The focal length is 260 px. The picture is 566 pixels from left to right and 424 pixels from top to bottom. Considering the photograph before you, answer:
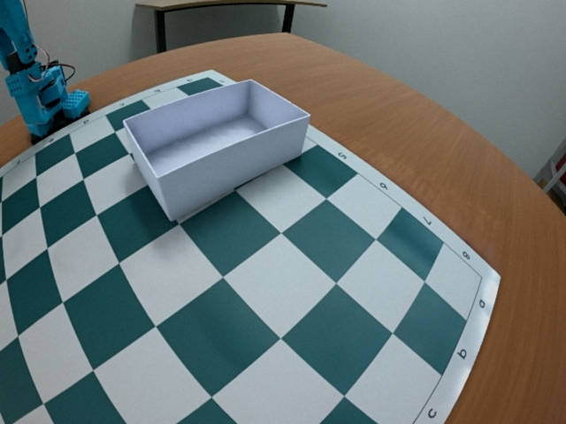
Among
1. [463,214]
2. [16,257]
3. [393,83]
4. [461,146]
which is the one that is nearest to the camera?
[16,257]

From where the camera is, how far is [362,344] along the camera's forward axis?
5.95 inches

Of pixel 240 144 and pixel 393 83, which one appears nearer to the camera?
pixel 240 144

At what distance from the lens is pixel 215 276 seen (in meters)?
0.169

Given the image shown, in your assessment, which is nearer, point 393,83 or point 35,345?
point 35,345

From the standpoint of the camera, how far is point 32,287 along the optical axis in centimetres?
12.8

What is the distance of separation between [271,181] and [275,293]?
10.5 centimetres

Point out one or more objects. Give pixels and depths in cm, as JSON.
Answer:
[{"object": "white box", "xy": [237, 120], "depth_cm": 28.3}]

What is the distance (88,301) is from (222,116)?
8.90 inches

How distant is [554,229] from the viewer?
27.7 cm

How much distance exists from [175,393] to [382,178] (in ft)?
0.866

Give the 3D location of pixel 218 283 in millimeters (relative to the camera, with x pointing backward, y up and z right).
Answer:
(-166, -49, -44)

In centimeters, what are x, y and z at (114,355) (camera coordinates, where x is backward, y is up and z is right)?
(-12.1, -9.2, -10.8)

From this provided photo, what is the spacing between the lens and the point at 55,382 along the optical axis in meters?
0.095

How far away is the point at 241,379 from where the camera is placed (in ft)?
0.423

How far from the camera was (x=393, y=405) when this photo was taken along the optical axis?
12.4 centimetres

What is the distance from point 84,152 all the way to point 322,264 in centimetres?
28.0

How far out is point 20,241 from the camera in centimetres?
14.7
